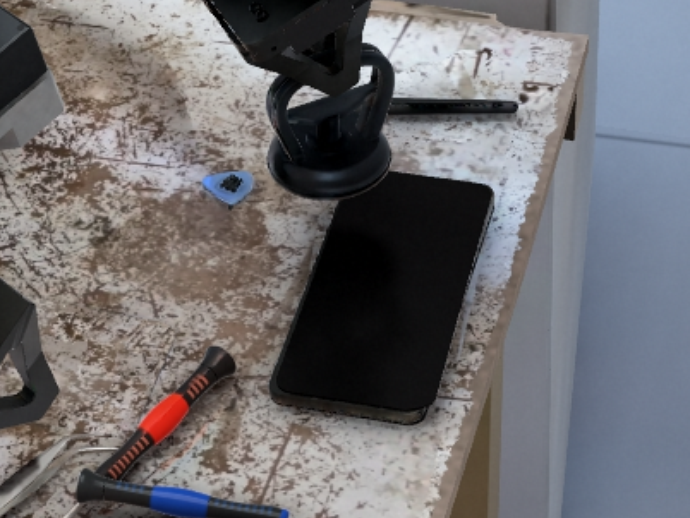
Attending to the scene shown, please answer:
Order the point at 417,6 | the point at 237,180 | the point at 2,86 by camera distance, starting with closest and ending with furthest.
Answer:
the point at 2,86
the point at 237,180
the point at 417,6

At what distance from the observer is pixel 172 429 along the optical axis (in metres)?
1.439

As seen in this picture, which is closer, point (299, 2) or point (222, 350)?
point (299, 2)

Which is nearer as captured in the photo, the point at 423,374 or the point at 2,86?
the point at 2,86

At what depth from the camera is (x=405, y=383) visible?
1.446 metres

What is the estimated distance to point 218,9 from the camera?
54.34 inches

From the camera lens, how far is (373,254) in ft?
4.948

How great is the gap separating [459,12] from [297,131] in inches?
7.87

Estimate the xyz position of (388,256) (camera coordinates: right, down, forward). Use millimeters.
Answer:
(20, -1, 1507)

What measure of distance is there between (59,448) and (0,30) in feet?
1.012

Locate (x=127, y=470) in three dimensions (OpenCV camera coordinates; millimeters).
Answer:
(-95, 93, 1424)

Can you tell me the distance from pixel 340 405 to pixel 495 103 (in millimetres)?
217

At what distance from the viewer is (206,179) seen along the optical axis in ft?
5.136

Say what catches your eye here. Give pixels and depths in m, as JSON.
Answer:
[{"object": "blue pick", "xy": [225, 198], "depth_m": 1.555}, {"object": "black suction cup", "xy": [302, 160], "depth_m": 1.486}, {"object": "steel curved tweezers", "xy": [30, 474], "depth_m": 1.419}, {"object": "black phone", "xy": [390, 340], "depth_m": 1.466}]

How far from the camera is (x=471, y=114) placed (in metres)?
1.591

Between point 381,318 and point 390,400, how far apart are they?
0.173 ft

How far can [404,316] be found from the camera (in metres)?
1.477

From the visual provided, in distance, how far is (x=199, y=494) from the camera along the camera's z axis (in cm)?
139.7
